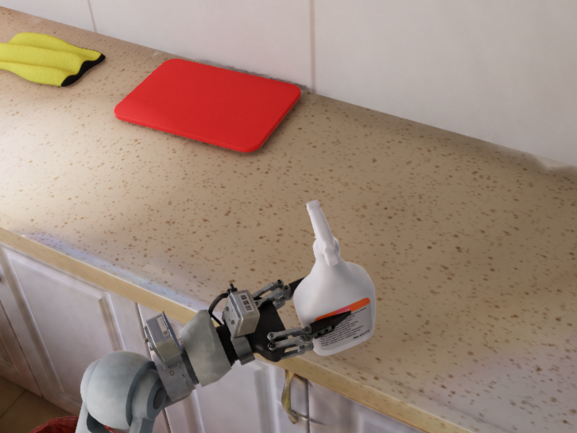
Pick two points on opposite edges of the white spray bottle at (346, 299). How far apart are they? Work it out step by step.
Real size: about 10.4 cm
Edge pixels: (297, 316), (375, 290)
Size in the image = sqrt((375 - 297)^2 + (316 - 290)^2) = 82 px
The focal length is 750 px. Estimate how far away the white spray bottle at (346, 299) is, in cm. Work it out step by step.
Distance from the camera = focal length * real size / size in the image = 750 * 10.4 / 82 = 95.1 cm
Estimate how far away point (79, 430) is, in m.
0.92
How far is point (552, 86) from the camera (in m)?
1.31
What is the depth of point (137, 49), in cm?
176.5
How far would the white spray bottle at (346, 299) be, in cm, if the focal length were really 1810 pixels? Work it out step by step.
Distance from the camera = focal length * real size / size in the image = 1810 * 10.4 / 82 = 229.6 cm
